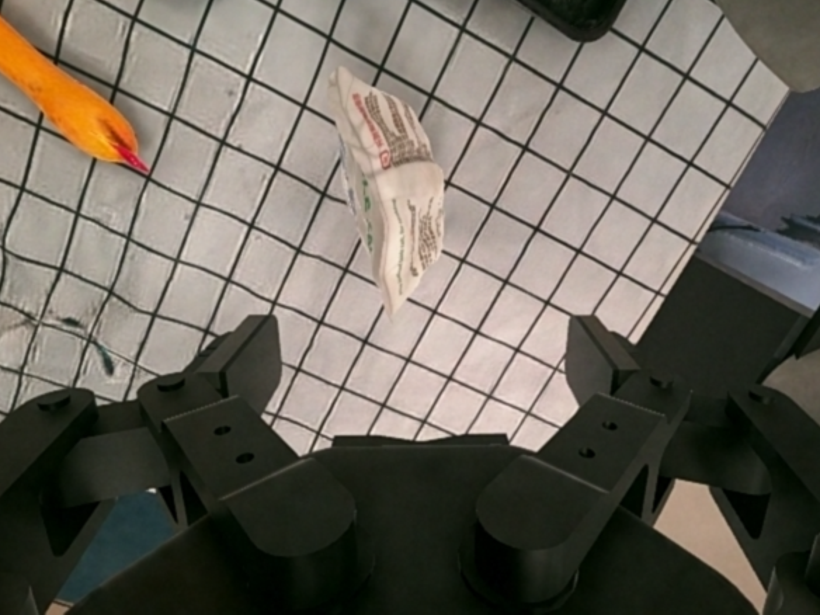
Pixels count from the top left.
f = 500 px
What's the distance to the white bag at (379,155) from the camera position? Roughly is fine. Tell me briefly.
Answer: 22 cm.
the surface at (378,141) less than 16 cm from the end effector fingertips
Answer: Yes.
How should the TCP move, along its own three axes, to reach the surface at (817,83)? Roughly is fine. Answer in a sentence.
Answer: Move 14 cm to the right, 8 cm up and 5 cm forward.
Figure out whether the white bag lies left or right of the hand. Tell me briefly.
Answer: Left.
